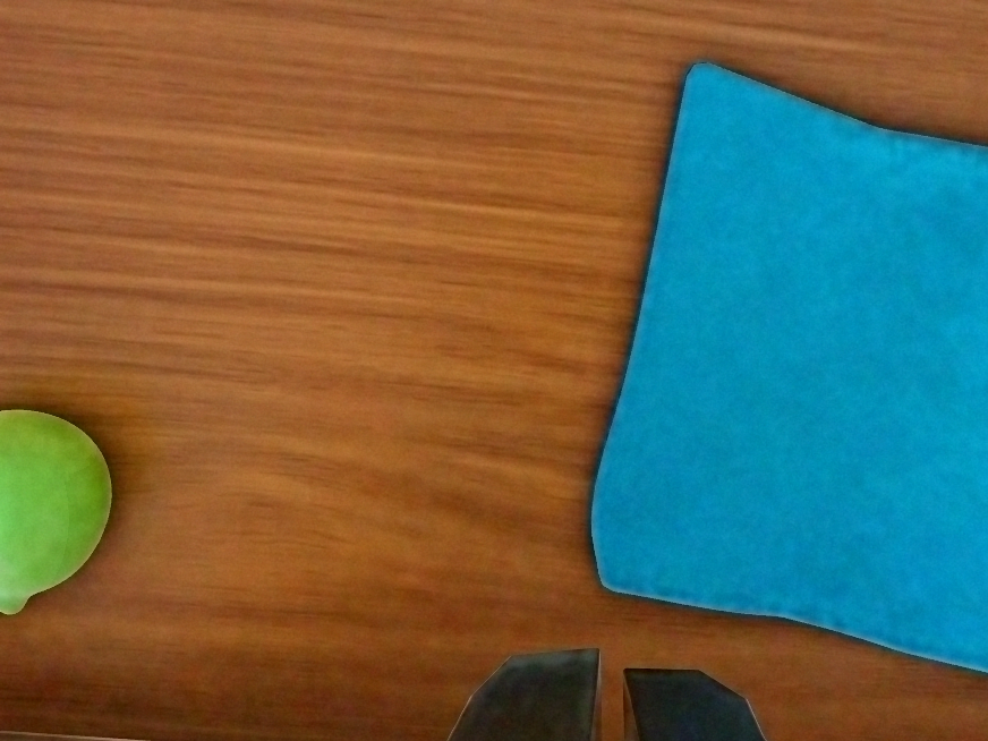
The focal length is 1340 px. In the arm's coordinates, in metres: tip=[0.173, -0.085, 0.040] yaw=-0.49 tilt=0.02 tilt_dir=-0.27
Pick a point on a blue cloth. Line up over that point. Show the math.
Blue cloth: at (977, 369)
Going straight down, the gripper lands at: (590, 439)
Gap right in the image: about 0.078 m
Gap up in the image: about 0.017 m
Image right, in the arm's axes = (cos(yaw), sin(yaw)) = (cos(-0.49), sin(-0.49)) = (0.882, -0.471)
Image up, in the arm's axes = (-sin(yaw), cos(yaw)) = (0.471, 0.882)
Move = gap right * image right + gap up * image up = 0.078 * (0.882, -0.471) + 0.017 * (0.471, 0.882) = (0.077, -0.022) m
New position = tip + move = (0.173, -0.085) + (0.077, -0.022) = (0.250, -0.107) m
Distance to move = sqrt(0.077^2 + (-0.022)^2) = 0.080 m
Already lined up (within 0.02 m)? 0.080 >= 0.02, so no
